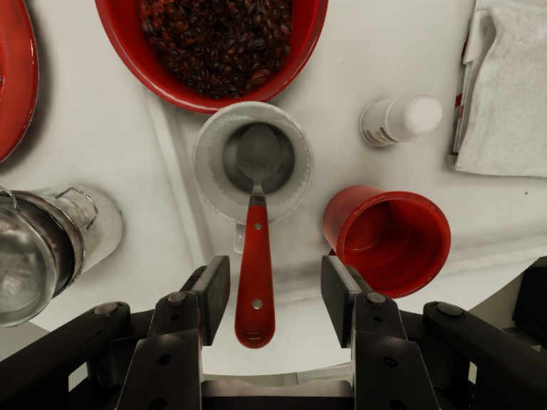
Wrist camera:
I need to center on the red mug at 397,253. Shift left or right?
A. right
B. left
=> A.
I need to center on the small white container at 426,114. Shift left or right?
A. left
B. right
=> B.
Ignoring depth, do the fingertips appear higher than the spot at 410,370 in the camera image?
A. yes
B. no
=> A.
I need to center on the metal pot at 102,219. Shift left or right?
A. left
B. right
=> A.
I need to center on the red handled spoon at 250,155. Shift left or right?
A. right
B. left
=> B.
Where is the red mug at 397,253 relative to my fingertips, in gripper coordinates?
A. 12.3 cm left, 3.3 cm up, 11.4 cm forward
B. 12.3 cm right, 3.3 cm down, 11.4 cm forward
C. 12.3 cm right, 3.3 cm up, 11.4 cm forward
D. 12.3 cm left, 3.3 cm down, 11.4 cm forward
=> B.
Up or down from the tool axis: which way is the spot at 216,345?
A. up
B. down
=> B.
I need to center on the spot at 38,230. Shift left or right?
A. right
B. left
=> B.
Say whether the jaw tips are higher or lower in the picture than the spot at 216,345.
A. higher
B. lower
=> A.
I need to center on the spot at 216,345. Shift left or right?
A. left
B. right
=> A.
